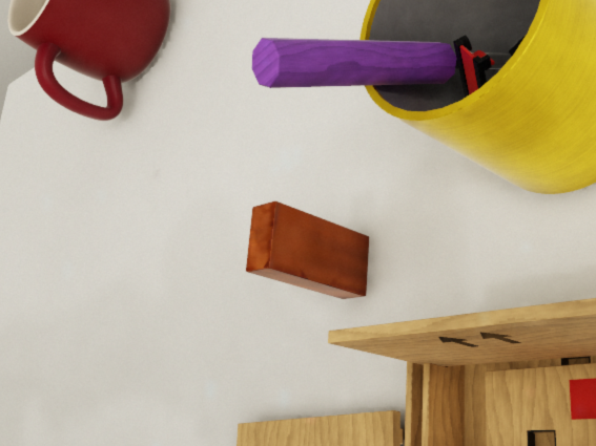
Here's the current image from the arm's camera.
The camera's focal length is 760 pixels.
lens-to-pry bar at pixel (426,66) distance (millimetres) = 256
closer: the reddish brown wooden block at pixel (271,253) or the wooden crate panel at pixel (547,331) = wooden crate panel
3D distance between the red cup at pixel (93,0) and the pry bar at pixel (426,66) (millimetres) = 323
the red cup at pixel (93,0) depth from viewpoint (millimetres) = 509
